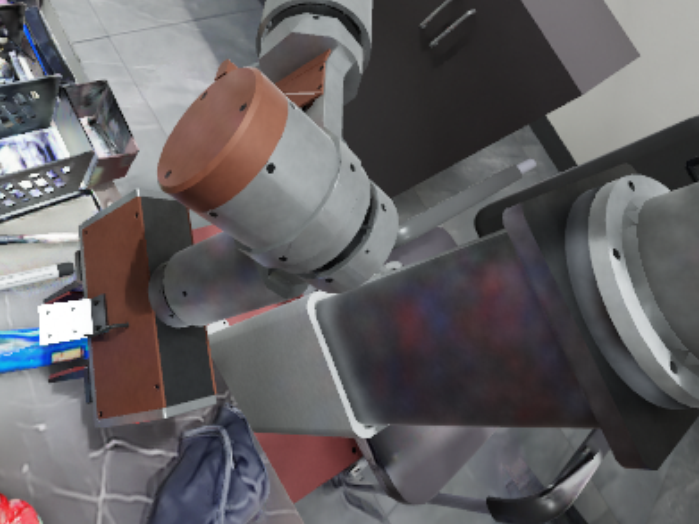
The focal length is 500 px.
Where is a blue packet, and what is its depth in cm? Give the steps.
Location: (25, 351)
Endpoints: (4, 330), (6, 373)
Size in pixels = √((6 - 4)² + (373 - 330)²) = 43 px
Real size ≈ 3.6 cm
Distance from the camera = focal length × real size / size in pixels = 500 × 3.6 / 43 = 41.9 cm
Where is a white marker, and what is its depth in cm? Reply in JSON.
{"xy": [25, 278], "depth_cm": 46.6}
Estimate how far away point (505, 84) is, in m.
1.310
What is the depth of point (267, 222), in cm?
20.9
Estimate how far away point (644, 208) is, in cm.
28.1
